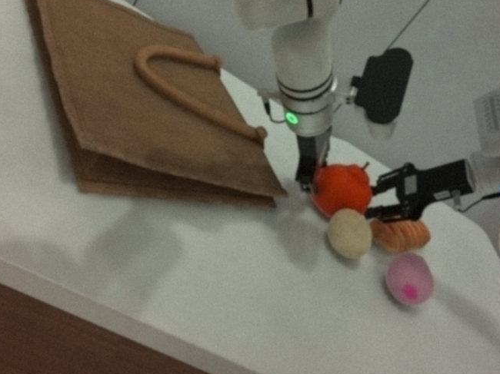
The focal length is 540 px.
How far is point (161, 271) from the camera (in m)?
0.487
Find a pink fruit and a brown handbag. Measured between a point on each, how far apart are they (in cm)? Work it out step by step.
Pink fruit: at (406, 279), depth ≈ 67.5 cm
Brown handbag: at (102, 34), depth ≈ 68.9 cm
Difference in the image plane ≈ 49.2 cm
Depth difference = 68.9 - 67.5 = 1.4 cm
Distance = sqrt(difference in the image plane^2 + depth difference^2) = sqrt(49.2^2 + 1.4^2) = 49.2 cm
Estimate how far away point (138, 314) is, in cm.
43.6
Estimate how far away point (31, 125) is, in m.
0.528
